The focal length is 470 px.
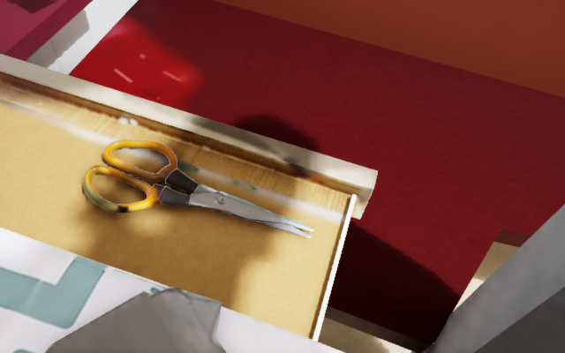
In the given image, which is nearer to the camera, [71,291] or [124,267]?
[71,291]

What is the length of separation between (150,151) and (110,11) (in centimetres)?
71.5

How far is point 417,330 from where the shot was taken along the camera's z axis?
2.153 ft

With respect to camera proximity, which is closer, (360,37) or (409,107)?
(409,107)

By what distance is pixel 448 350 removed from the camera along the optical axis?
0.554 m

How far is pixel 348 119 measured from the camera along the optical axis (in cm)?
89.3

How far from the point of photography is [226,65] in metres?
0.949

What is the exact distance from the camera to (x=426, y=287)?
698mm

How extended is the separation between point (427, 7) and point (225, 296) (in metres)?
0.831

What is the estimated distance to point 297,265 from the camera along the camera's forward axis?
0.319 m

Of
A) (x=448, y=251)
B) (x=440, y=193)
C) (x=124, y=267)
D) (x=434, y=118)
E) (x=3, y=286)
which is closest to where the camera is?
(x=3, y=286)

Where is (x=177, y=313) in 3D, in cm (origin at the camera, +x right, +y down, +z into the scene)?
(-4.4, 5.7, 19.6)

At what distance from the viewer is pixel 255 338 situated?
0.643 ft

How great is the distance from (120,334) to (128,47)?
862 millimetres

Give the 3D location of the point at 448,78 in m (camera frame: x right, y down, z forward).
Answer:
(0.352, -0.208, 1.001)

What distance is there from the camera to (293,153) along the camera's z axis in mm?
361

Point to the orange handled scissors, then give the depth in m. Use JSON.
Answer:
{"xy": [203, 191], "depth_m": 0.341}

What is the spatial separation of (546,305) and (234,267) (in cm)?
23.5
